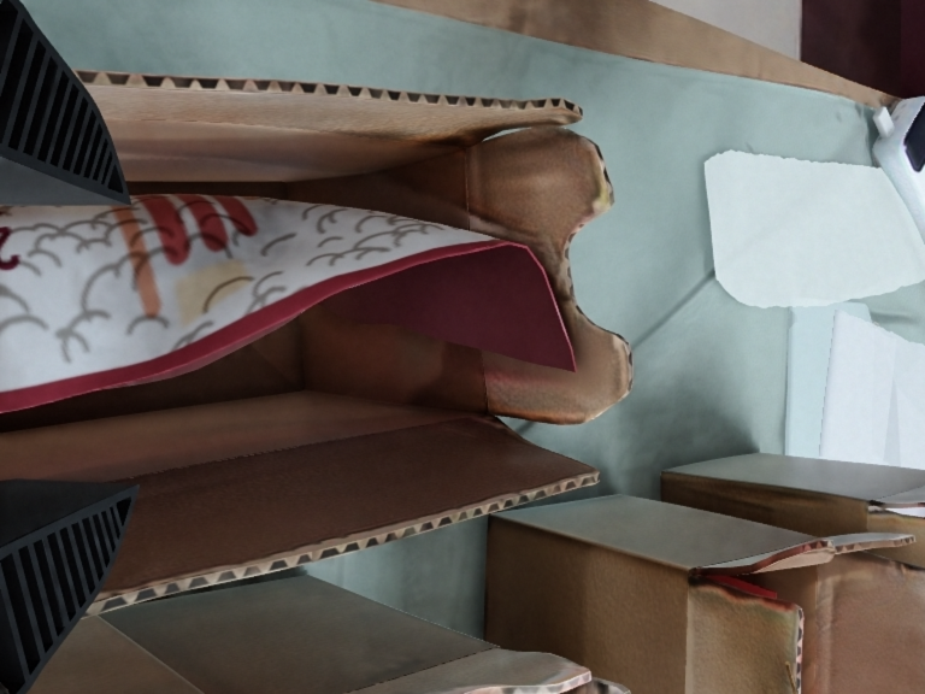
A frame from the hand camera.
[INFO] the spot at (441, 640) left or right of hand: right
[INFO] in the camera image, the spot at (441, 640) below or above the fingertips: below
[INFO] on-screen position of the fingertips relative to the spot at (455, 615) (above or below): above
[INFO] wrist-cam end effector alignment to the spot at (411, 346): right 1.6cm / down 0.4cm
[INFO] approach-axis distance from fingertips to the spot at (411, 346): 22.6cm
